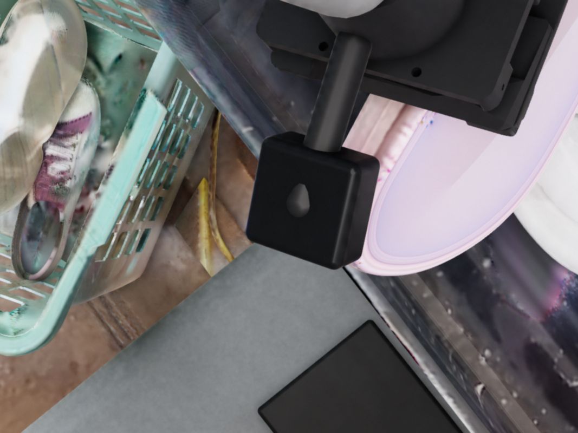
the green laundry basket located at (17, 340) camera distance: 120 cm
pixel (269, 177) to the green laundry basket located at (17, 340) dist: 74 cm
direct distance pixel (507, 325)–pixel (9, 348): 56 cm
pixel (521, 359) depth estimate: 77 cm
